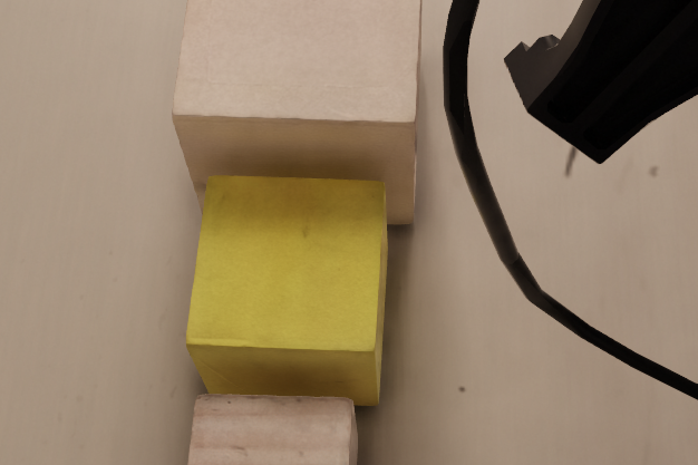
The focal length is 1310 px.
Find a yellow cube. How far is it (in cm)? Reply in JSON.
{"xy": [261, 275], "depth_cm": 42.6}
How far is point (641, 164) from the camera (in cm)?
51.4
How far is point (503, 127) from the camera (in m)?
0.521
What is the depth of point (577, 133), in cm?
23.6
